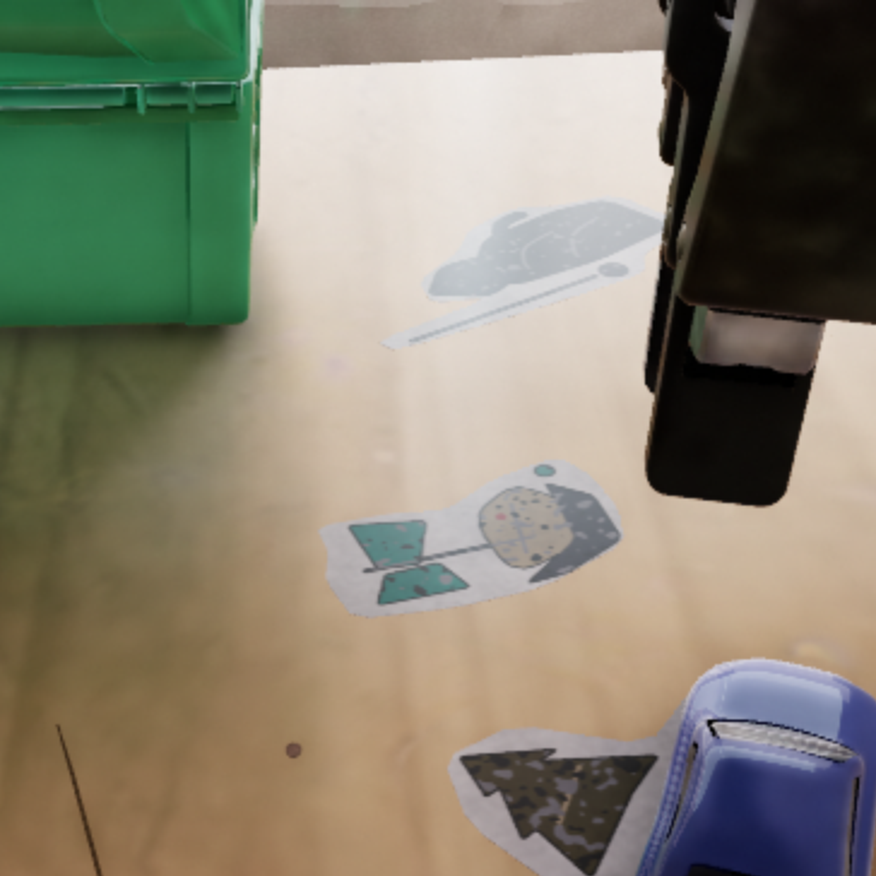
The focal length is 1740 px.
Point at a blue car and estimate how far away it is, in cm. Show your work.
Position in the image: (802, 795)
Edge pixels: (657, 810), (871, 864)
Size in pixels = √((871 − 657)² + (864 − 810)²) = 221 px
Actual size ≈ 3.1 cm
Depth = focal length × actual size ÷ size in pixels = 1740 × 3.1 ÷ 221 = 24.4 cm
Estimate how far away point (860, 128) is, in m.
0.194
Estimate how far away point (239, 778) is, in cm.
28.9
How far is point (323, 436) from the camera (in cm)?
37.1
